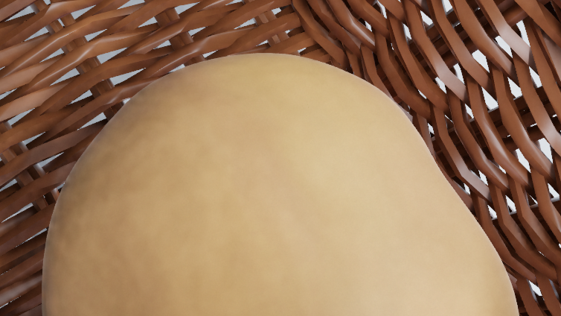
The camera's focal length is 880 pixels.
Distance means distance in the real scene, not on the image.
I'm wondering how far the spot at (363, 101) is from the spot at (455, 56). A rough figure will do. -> 6 cm
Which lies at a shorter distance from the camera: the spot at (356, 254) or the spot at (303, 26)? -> the spot at (356, 254)
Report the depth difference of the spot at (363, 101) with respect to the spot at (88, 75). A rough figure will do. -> -6 cm
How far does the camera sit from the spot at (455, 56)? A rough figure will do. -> 16 cm
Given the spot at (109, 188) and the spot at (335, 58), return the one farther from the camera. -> the spot at (335, 58)
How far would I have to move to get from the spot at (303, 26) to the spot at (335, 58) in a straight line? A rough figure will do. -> 1 cm
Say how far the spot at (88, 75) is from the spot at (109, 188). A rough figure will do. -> 8 cm
